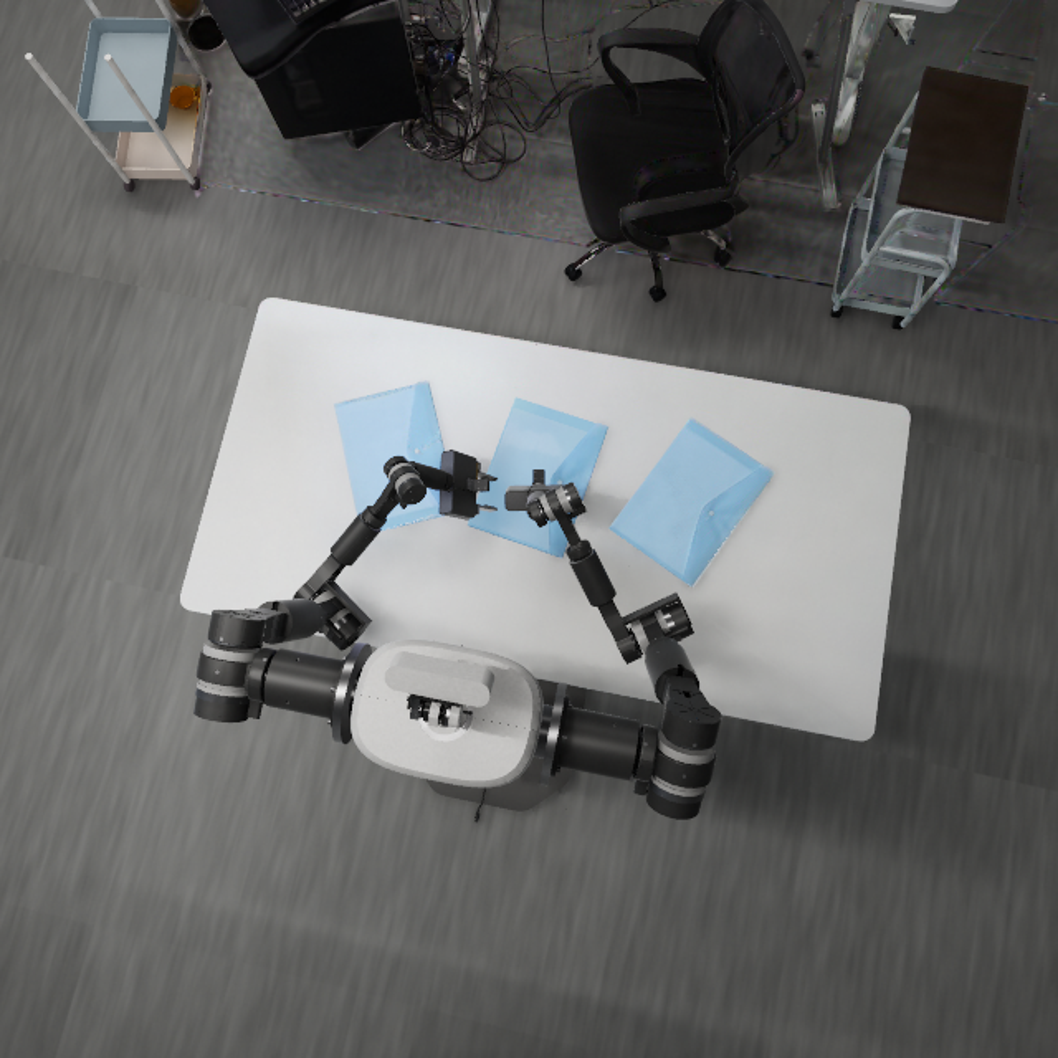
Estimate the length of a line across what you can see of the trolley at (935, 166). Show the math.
Actual span: about 76.0 cm
Edges: (904, 326), (955, 71)
Span in pixels = sqrt((955 - 904)^2 + (326 - 71)^2) = 260 px
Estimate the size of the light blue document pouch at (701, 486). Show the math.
Actual span: about 34.0 cm
Edges: (650, 558), (732, 444)
Span in pixels = sqrt((732 - 650)^2 + (558 - 444)^2) = 140 px
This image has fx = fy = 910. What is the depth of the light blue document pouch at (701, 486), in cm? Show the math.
Distance from the camera = focal length * actual span / span in pixels = 910 * 34.0 / 140 = 221.0 cm
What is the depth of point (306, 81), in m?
2.883
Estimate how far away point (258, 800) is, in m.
2.754
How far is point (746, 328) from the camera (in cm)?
302.9
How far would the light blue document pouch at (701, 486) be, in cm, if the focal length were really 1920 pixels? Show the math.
Distance from the camera = focal length * actual span / span in pixels = 1920 * 34.0 / 140 = 466.3 cm
